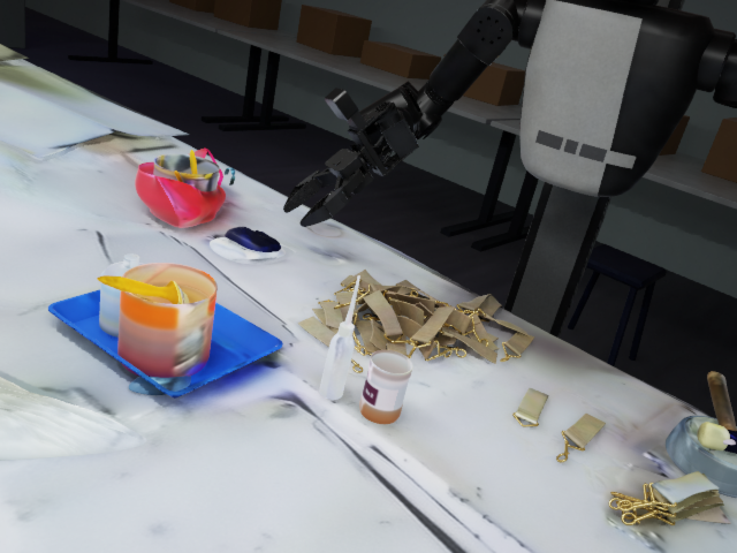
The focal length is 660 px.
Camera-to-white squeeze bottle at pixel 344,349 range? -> 93.1 cm
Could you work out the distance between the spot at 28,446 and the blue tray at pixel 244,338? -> 37.4 cm
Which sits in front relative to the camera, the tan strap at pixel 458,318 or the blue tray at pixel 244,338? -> the blue tray
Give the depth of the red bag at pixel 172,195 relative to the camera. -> 134.5 cm
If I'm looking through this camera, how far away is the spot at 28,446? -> 74.2 cm
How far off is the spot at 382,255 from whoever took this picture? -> 152.0 cm
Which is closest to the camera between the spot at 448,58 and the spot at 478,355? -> the spot at 478,355
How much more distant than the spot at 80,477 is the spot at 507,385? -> 37.2 cm
